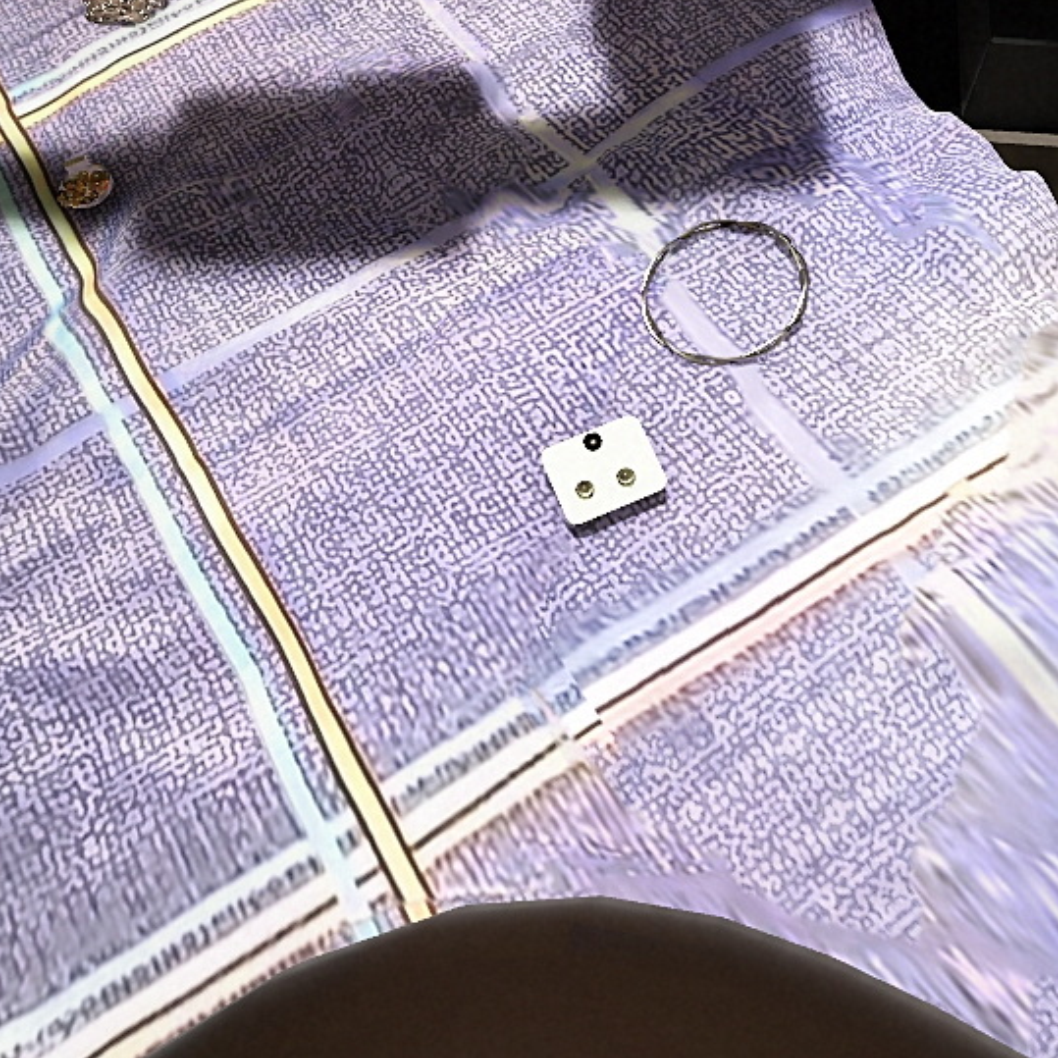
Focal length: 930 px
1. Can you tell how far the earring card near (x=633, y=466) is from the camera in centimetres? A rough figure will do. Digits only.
26
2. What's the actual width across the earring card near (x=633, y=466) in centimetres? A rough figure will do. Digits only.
3
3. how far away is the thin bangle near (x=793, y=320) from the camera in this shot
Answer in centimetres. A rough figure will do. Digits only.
28
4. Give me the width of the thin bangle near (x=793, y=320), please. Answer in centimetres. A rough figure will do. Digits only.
5
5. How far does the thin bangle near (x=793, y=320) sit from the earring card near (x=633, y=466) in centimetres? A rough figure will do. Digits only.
7
